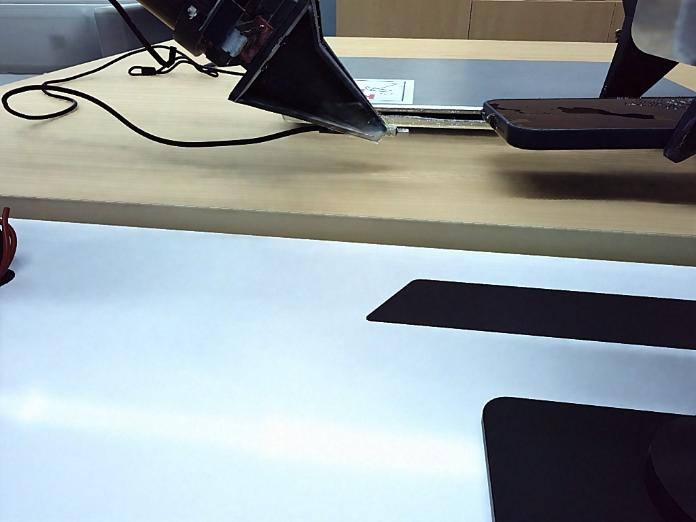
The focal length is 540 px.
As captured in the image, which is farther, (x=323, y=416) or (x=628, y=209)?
(x=628, y=209)

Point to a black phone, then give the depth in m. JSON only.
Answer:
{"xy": [590, 113], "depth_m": 0.289}

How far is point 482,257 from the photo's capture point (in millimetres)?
236

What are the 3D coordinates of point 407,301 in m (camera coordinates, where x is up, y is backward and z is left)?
(-0.015, -0.197, -0.022)

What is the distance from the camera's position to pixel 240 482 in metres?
0.124

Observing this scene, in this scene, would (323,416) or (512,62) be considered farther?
(512,62)

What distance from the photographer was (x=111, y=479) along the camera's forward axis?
0.409ft

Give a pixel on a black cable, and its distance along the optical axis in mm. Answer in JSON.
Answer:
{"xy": [121, 118], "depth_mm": 329}

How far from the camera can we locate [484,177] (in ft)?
1.024

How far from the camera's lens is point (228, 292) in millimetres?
203

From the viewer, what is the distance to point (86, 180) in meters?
0.303

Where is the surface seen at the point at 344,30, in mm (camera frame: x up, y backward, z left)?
(864, -2006, 11)

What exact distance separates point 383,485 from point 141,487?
0.056 metres

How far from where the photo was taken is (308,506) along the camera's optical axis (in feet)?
0.390

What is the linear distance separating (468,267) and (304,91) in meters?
0.135

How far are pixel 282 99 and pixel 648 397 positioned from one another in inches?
8.69

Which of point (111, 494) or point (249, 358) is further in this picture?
point (249, 358)

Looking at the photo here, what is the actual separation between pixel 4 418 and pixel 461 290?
152 mm

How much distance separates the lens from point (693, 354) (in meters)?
0.171
